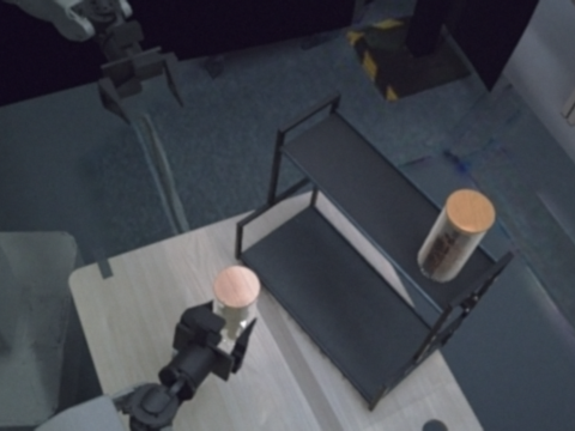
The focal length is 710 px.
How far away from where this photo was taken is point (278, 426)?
1.254 meters

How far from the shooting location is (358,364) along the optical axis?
1.310 metres

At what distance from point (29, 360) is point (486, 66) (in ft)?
5.340

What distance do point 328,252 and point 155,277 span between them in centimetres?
34.5

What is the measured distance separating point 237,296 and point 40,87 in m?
1.589

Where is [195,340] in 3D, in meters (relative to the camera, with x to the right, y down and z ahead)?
(-0.132, 0.181, 1.033)

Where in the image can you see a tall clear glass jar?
(439, 248)

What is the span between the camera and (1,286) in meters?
1.589

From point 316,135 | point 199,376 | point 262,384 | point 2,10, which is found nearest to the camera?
point 199,376

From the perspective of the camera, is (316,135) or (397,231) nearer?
(397,231)

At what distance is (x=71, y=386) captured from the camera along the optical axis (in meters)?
1.775

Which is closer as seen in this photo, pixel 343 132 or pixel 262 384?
pixel 343 132

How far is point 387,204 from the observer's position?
1.131 metres

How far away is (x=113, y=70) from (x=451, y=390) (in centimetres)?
82.6

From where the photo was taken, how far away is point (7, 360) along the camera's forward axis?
168.2 centimetres

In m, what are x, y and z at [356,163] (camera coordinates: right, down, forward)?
(0.114, -0.086, 1.166)

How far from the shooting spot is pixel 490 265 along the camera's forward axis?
1.092 m

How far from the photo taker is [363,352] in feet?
4.341
